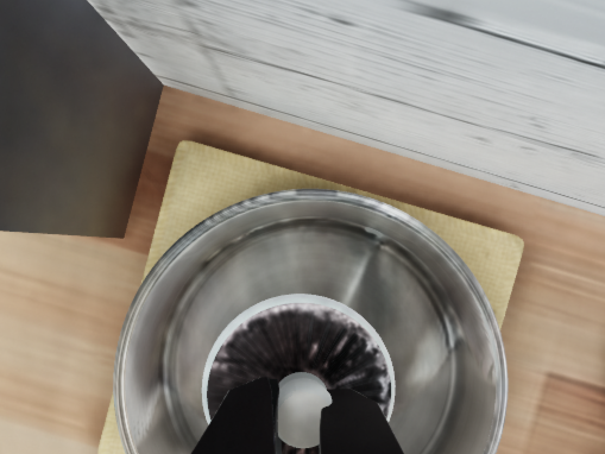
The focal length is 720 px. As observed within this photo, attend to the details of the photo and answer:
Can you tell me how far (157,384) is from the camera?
20.8 cm

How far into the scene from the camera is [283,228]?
213 millimetres

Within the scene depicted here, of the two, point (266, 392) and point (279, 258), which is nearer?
point (266, 392)

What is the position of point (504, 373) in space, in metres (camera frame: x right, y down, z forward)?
(0.051, 0.037, 0.180)

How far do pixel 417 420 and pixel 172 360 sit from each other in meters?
0.074

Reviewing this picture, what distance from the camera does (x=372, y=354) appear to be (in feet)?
0.546

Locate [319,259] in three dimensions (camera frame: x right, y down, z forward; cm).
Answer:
(0.5, 1.0, 21.2)

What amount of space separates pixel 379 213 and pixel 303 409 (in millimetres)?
59

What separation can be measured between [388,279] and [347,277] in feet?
0.039

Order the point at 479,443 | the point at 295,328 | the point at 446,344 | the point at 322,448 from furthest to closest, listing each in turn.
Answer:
the point at 446,344 → the point at 479,443 → the point at 295,328 → the point at 322,448

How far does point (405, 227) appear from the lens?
0.185m

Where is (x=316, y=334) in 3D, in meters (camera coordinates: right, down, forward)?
(0.003, 0.025, 0.165)

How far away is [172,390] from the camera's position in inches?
8.35

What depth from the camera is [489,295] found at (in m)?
0.211

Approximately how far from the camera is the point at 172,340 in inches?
8.36

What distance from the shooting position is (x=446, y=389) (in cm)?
20.9

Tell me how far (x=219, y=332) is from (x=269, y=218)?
3.8cm

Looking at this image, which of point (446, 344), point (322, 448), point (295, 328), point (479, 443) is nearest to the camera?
point (322, 448)

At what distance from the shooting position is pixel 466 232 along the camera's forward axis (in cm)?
21.2

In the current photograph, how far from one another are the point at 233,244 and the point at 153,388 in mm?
47

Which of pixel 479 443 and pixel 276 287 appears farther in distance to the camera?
pixel 276 287

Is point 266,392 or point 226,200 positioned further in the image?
point 226,200

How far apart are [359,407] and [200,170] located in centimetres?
9.6
